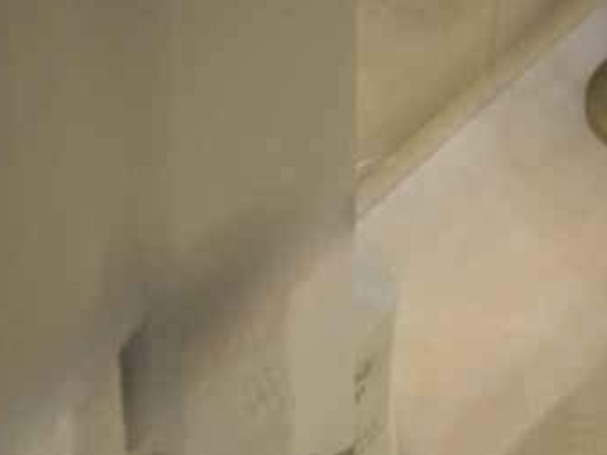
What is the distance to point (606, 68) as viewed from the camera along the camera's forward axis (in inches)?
60.33

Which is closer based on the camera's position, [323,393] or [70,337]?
[70,337]

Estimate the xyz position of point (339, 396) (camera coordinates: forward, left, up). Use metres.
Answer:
(0.800, -0.008, -0.039)

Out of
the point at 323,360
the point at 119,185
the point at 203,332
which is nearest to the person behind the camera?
the point at 119,185

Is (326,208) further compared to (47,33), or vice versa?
(326,208)

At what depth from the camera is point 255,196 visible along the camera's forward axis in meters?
0.713

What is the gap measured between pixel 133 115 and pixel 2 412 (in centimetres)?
6.4

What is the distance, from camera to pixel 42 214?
65.4 cm

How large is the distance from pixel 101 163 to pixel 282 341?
0.102 m

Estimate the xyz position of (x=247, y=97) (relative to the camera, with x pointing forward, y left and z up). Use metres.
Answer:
(0.689, 0.011, 0.026)

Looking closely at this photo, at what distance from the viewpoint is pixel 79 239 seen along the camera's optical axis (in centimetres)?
67.5

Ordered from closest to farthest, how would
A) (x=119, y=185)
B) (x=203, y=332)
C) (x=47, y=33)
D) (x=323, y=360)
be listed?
(x=47, y=33) < (x=119, y=185) < (x=203, y=332) < (x=323, y=360)

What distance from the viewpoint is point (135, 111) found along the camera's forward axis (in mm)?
668

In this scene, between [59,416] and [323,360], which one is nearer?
[59,416]

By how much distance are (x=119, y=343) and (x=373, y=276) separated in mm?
590

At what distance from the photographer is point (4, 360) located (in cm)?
66.8

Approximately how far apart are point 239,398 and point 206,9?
12.8cm

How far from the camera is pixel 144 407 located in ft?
2.428

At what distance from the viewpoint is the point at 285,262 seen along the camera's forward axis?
2.430 ft

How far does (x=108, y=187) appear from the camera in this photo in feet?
2.226

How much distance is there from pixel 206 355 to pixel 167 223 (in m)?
0.051

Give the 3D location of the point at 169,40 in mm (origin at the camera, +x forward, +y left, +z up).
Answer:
(653, 25, 35)

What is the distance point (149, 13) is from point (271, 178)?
3.08 inches
